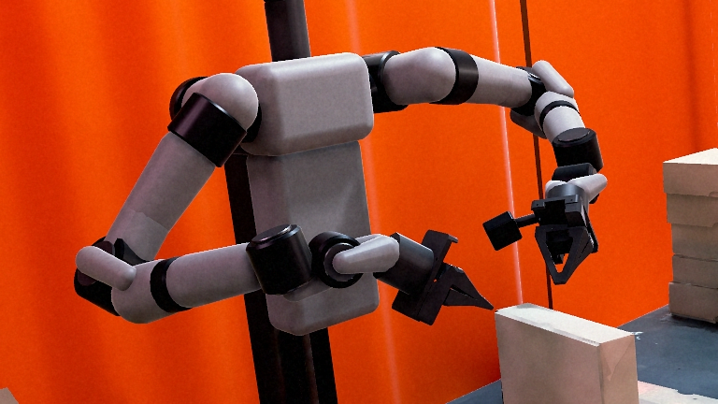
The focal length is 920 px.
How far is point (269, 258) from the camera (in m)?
0.964
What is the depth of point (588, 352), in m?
1.024
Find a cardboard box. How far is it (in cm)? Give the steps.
Location: (705, 243)
Edge pixels: (693, 256), (696, 226)
Size in pixels = √((696 − 693)² + (256 − 226)²) = 30 px
Real size ≈ 5.0 cm
Distance = focal length × real size ÷ size in pixels = 920 × 5.0 ÷ 30 = 153.3 cm
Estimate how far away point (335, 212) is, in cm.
140.9
